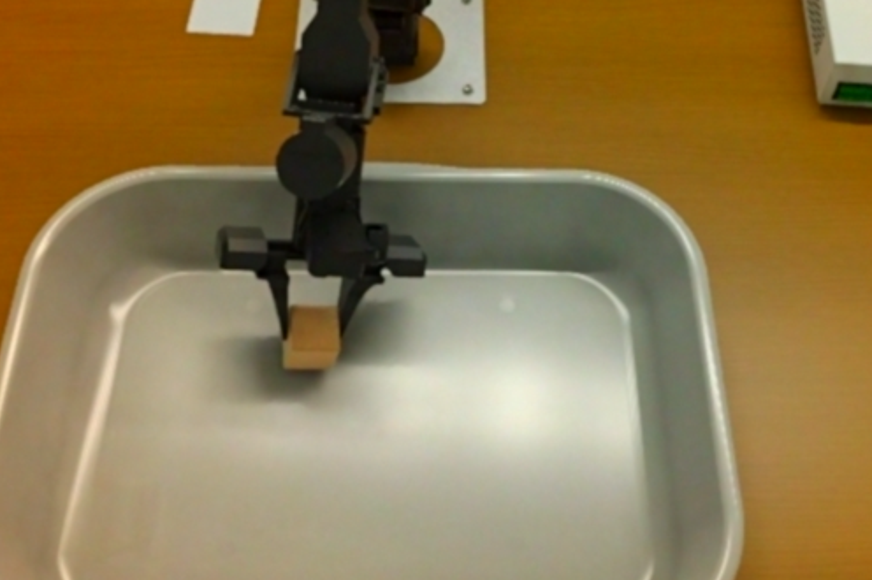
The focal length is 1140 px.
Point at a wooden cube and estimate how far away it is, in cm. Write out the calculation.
Pixel: (313, 336)
Edges: (311, 305), (311, 368)
Size in pixels = 368 - 305 = 63 px
Real size ≈ 6.1 cm
Depth = focal length · real size / size in pixels = 1140 · 6.1 / 63 = 110.4 cm
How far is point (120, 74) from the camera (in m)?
1.293
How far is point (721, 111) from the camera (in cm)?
132.3
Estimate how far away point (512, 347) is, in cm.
112.2
